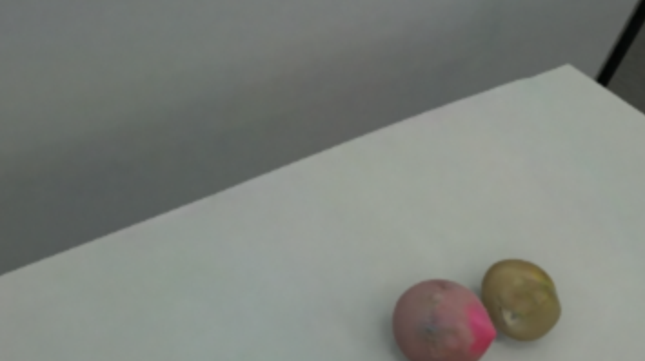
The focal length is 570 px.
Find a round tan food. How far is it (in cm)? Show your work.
Position in the image: (518, 296)
Opposite edges: (521, 259), (521, 340)
Size in pixels = 340 - 259 = 81 px
Real size: about 6.5 cm
Depth = focal length * real size / size in pixels = 570 * 6.5 / 81 = 45.7 cm
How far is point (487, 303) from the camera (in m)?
0.46
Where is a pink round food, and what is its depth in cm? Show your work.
Position in the image: (453, 345)
Opposite edges: (398, 348), (483, 305)
Size in pixels = sqrt((483 - 398)^2 + (348 - 305)^2) = 95 px
Real size: about 7.1 cm
Depth = focal length * real size / size in pixels = 570 * 7.1 / 95 = 42.6 cm
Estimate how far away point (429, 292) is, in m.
0.42
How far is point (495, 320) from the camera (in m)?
0.46
